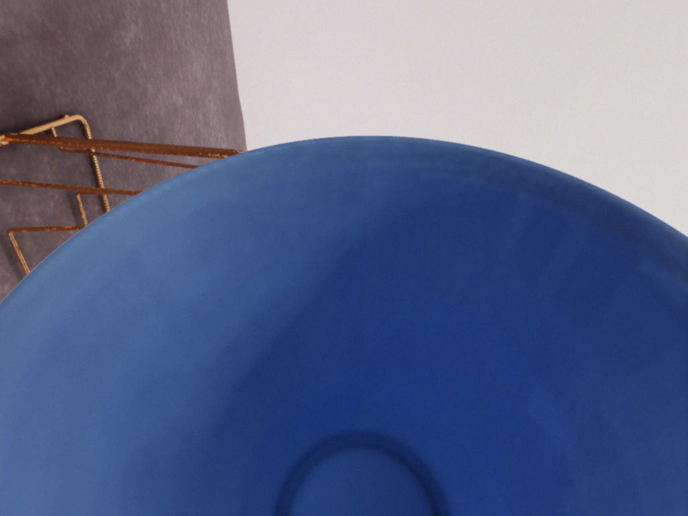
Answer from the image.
The distance between the lens and the gold wire cup rack located at (x=162, y=148) is 22.9 centimeters.
Comparing point (x=507, y=222) and point (x=282, y=337), the smaller distance from the camera belongs to point (x=507, y=222).
In this image, the depth of point (x=544, y=417) is roughly 6.5 centimeters.
Point (x=366, y=207) lies at roughly 7.3 centimeters from the camera.
The direct distance between the gold wire cup rack located at (x=162, y=148) and point (x=544, y=417) works out to 24.4 centimeters.
The depth at point (x=451, y=320) is 8.1 centimeters.
The segment joining point (x=46, y=72) and point (x=507, y=222) has a length of 34.1 centimeters.
From where the picture was taken, point (x=46, y=72) is about 26.3 centimeters away.
